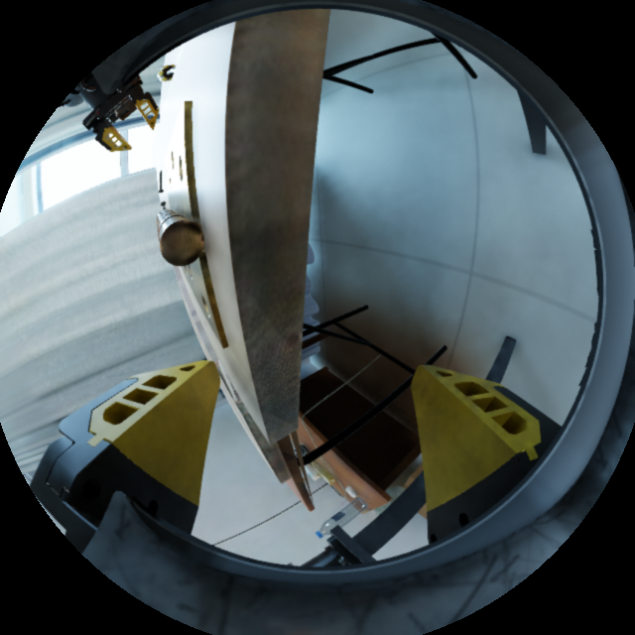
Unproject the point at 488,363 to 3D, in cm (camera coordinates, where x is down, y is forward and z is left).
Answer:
(16.6, 66.0, -61.7)

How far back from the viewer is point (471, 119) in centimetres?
39.9

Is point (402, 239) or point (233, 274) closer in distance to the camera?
point (233, 274)

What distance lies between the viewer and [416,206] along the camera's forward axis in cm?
70.9

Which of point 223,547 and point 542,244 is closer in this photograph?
point 542,244

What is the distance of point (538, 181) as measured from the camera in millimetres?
338

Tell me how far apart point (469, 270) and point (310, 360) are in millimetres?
1397

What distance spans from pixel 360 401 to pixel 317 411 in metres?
0.270

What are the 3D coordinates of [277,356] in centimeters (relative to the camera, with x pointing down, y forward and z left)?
(1.1, 6.3, 1.1)

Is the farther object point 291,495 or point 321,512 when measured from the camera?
point 291,495

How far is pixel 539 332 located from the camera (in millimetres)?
477

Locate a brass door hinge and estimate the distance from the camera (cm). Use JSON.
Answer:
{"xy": [187, 229], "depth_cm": 4.8}

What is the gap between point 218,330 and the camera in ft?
0.229

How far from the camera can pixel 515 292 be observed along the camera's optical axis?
1.708 feet

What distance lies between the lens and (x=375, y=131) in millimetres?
684

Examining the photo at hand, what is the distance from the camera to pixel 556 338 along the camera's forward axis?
42.8 centimetres

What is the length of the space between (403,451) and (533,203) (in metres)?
1.189

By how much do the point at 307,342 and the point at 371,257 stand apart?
2.111 feet
